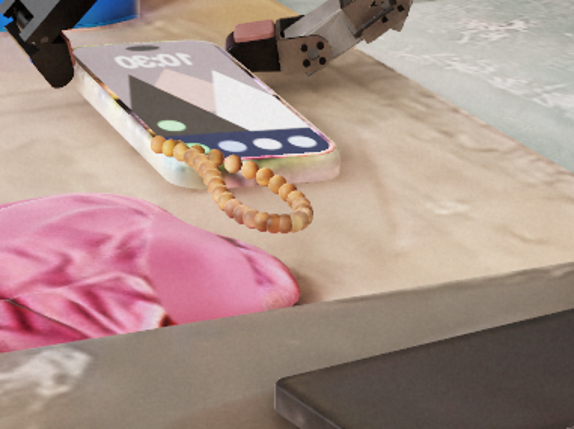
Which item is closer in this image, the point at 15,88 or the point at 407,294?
the point at 407,294

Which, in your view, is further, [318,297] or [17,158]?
[17,158]

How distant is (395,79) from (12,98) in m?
0.198

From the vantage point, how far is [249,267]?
0.848 m

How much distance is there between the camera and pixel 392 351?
0.691 m

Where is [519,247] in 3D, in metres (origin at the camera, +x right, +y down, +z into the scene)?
(0.095, 0.014, 0.917)

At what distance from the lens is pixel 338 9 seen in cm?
112.3

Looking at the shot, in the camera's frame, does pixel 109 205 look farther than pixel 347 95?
No

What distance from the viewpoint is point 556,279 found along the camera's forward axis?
77.6 cm

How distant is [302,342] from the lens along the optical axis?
0.723 meters

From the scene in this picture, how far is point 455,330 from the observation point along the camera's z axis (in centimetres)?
73.2

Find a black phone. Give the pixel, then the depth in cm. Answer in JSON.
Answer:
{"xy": [466, 401], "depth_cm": 65.5}

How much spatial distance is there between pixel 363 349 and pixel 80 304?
0.123 metres

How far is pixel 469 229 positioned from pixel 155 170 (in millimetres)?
158

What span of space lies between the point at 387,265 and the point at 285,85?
0.880ft

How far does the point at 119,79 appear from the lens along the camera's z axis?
1.082 metres

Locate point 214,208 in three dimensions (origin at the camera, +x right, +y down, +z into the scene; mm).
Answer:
(-31, -3, 964)

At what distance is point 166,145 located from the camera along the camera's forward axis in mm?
963
